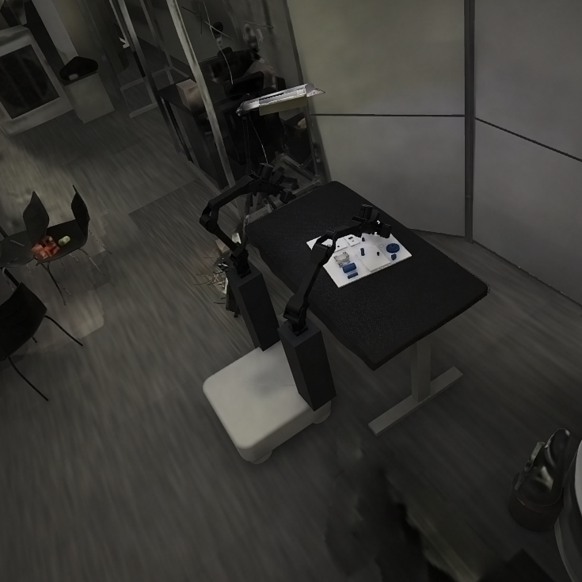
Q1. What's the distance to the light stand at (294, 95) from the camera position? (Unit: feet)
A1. 6.4 feet

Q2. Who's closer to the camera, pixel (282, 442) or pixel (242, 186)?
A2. pixel (242, 186)

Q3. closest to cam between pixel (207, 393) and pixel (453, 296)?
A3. pixel (453, 296)

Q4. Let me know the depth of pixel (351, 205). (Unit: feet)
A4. 8.8 feet

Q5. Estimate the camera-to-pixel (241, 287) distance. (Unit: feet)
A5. 7.9 feet

